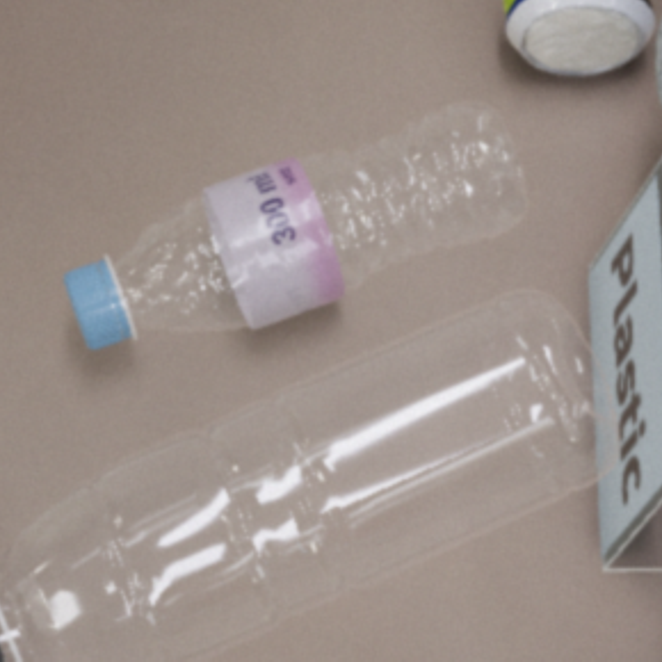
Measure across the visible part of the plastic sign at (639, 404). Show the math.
True span ≈ 12.9 cm
Endpoints: (630, 203), (647, 570)
Apparent span = √((647 - 630)² + (570 - 203)²) = 367 px
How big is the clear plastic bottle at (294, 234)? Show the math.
True span ≈ 15.1 cm
Endpoints: (118, 297), (518, 156)
Apparent span = √((518 - 118)² + (297 - 156)²) = 424 px
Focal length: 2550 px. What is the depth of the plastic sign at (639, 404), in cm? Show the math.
Depth = focal length × true span / apparent span = 2550 × 12.9 / 367 = 89.6 cm
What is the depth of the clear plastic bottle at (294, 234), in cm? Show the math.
Depth = focal length × true span / apparent span = 2550 × 15.1 / 424 = 90.8 cm
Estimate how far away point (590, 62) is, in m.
0.974
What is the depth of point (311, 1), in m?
1.010
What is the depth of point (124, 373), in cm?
92.9
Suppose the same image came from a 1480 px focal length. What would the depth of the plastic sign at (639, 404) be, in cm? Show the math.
Depth = focal length × true span / apparent span = 1480 × 12.9 / 367 = 52.0 cm
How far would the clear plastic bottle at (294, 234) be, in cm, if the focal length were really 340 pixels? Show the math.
Depth = focal length × true span / apparent span = 340 × 15.1 / 424 = 12.1 cm
